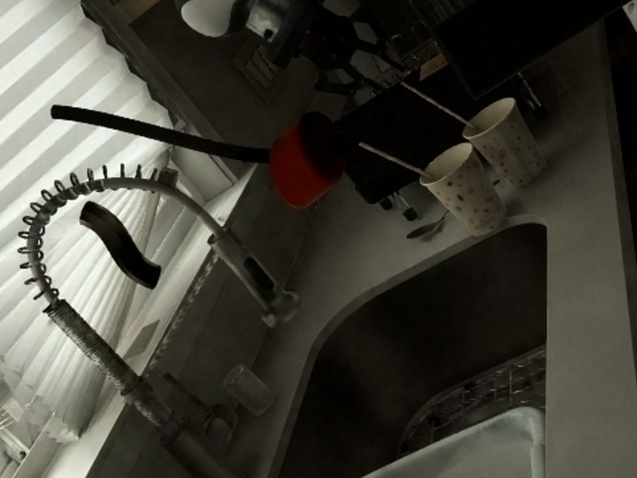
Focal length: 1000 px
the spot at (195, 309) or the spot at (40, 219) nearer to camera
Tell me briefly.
The spot at (40, 219) is closer.

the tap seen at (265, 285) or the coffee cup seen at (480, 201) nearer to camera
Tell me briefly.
The tap is closer.

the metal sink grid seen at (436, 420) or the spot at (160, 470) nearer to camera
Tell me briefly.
The spot at (160, 470) is closer.

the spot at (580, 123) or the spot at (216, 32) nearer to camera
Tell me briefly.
The spot at (216, 32) is closer.

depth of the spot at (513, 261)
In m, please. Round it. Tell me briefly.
I'd say 1.4 m.

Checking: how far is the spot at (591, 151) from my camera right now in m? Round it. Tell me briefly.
1.4 m from the camera.

